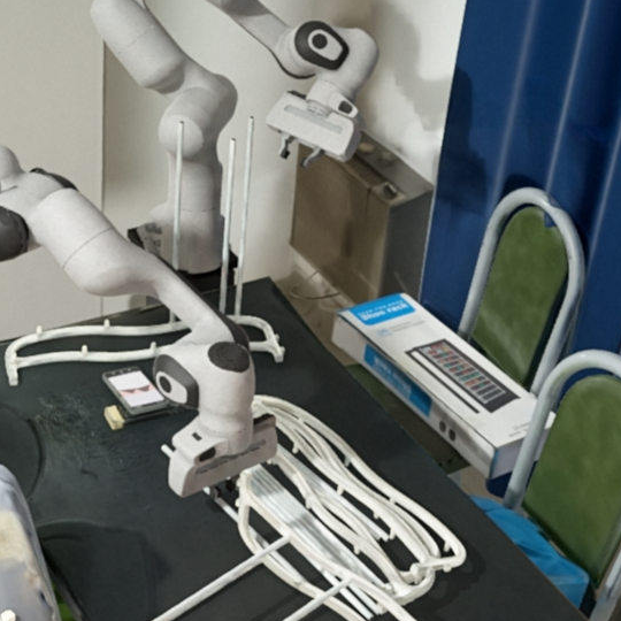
which one closer to camera, point (182,117) or point (347,222)?
A: point (182,117)
B: point (347,222)
A

Which is closer to where the photo was taken from, point (520,374) or point (173,301)?
A: point (173,301)
B: point (520,374)
A

need distance the chair seen at (510,309) to point (347,222)
A: 1.3ft
B: 2.1ft
B

What distance separates point (340,549) from point (520,374)?
A: 30.8ft
B: 2.9ft
C: 14.1ft
D: 6.4ft
B

Estimate the distance that separates point (182,117) and point (168,47).
A: 0.5ft
B: 0.3ft
A

Please compare point (168,47) and point (373,240) and say which is nearer to the camera.
A: point (168,47)
B: point (373,240)
A

Find the depth of point (340,549).
A: 31.2ft
B: 8.1ft
C: 61.4ft
D: 15.9ft
B

I'd like the distance from the camera to the chair seen at (510,309).
A: 7.2ft
B: 10.6ft
C: 4.9ft
B

